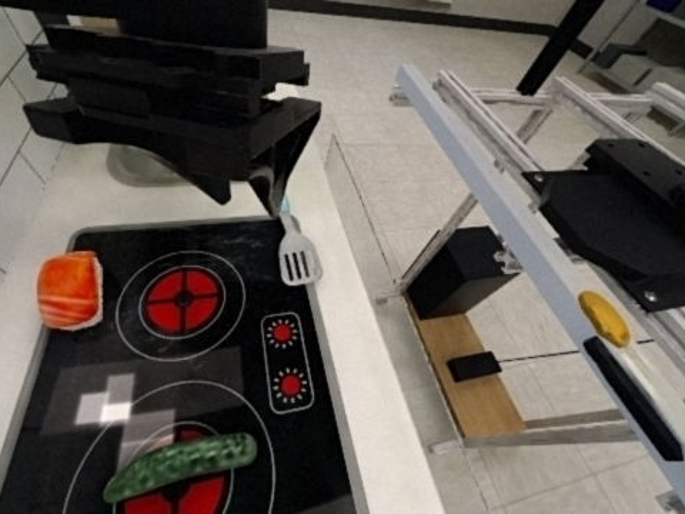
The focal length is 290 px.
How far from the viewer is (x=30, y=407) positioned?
0.480 ft

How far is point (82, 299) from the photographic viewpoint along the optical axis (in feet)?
0.535

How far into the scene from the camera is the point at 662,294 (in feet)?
0.742

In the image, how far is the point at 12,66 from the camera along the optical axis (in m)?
0.208

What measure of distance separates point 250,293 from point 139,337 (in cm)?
8.2

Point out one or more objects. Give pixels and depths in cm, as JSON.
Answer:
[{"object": "spatula", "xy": [297, 242], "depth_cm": 24.3}, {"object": "green cucumber", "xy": [153, 464], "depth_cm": 13.6}]

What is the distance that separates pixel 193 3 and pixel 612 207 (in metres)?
0.314

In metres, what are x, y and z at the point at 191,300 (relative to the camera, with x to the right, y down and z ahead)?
(-0.119, 0.033, 0.206)

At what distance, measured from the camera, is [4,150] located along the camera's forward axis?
19.4 cm

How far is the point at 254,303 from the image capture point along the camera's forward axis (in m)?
0.217

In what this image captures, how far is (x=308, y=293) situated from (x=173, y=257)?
117mm

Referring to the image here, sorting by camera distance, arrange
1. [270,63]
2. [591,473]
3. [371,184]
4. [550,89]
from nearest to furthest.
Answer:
[270,63], [550,89], [591,473], [371,184]

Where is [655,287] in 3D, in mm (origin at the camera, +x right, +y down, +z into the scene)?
(214, 21, 229)

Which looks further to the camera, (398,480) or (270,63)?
(398,480)

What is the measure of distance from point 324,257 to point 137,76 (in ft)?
0.653

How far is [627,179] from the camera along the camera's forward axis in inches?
10.90

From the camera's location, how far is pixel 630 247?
0.760 feet

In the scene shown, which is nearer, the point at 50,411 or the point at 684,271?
the point at 50,411
